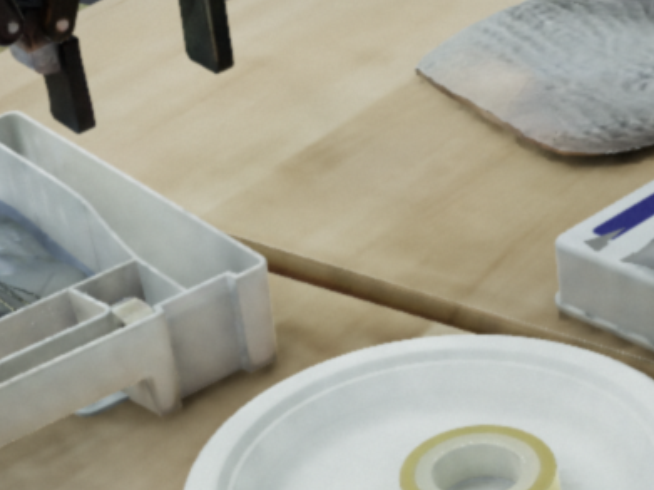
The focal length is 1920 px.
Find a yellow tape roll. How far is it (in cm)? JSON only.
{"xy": [479, 450], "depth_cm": 57.0}
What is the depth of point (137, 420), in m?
0.661
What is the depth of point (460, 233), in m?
0.739
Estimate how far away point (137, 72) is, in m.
0.949
